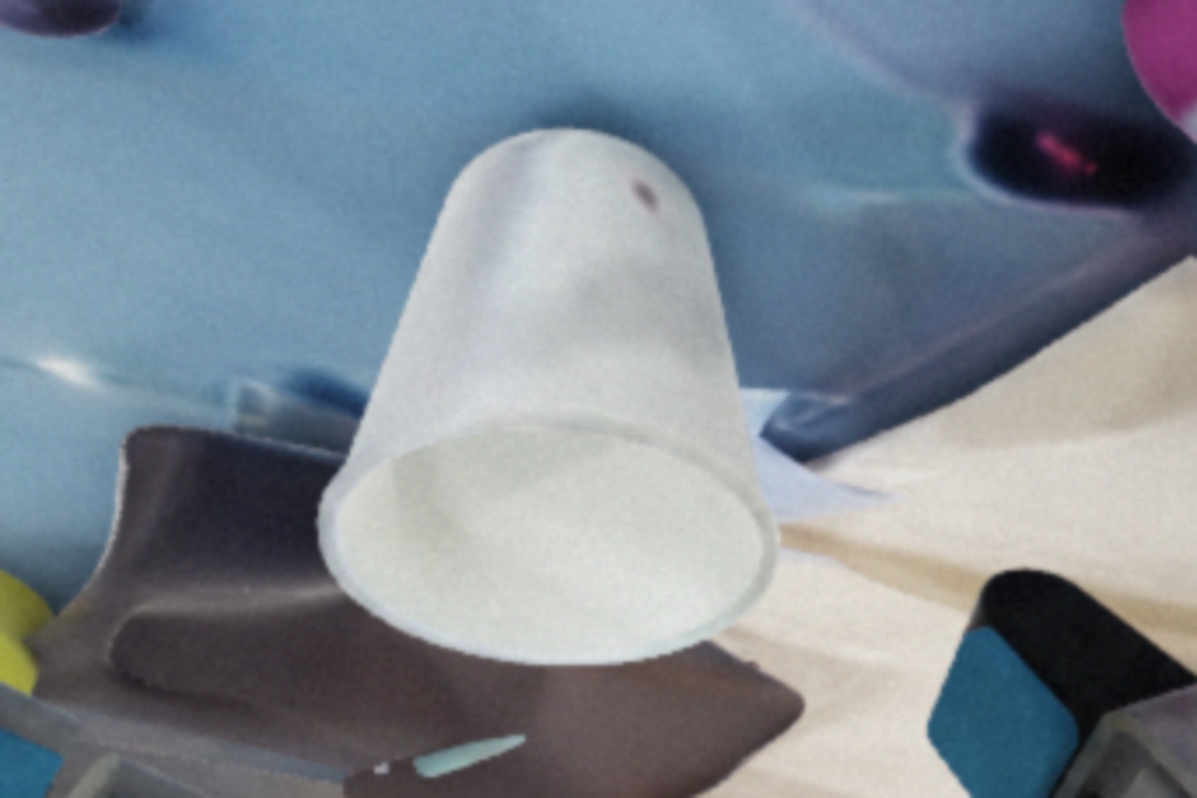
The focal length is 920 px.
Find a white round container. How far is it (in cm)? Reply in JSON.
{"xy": [558, 488], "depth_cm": 19.0}
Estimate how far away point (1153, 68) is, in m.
0.135
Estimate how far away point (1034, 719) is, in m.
0.104
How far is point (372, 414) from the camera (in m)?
0.134
